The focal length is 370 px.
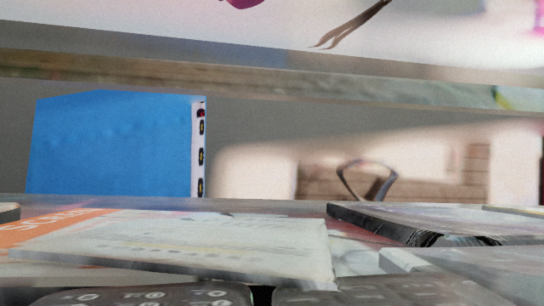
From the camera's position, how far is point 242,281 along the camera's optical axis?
9.9 centimetres

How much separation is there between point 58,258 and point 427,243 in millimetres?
178

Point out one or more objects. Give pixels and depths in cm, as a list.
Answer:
- flat white rectangle (219, 242): 13.3 cm

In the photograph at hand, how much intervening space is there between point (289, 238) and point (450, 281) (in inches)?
2.32

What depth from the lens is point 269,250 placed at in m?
0.12

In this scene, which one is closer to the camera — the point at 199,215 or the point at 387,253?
the point at 387,253

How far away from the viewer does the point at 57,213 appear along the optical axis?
0.733ft

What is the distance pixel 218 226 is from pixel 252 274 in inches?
2.71

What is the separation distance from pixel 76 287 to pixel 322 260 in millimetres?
68

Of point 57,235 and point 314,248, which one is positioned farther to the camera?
point 57,235

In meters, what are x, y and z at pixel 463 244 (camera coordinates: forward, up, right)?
(0.184, -0.045, 0.094)

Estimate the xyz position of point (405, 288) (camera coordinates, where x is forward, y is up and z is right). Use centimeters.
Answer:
(9.6, -3.5, 3.4)

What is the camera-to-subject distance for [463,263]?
13.6 cm

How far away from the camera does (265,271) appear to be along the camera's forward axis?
0.332 feet

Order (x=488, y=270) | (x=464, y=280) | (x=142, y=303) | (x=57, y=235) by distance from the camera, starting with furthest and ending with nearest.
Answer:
1. (x=57, y=235)
2. (x=488, y=270)
3. (x=464, y=280)
4. (x=142, y=303)

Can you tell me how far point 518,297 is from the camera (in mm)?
102

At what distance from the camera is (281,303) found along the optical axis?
0.09 metres

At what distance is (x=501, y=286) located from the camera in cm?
11.1
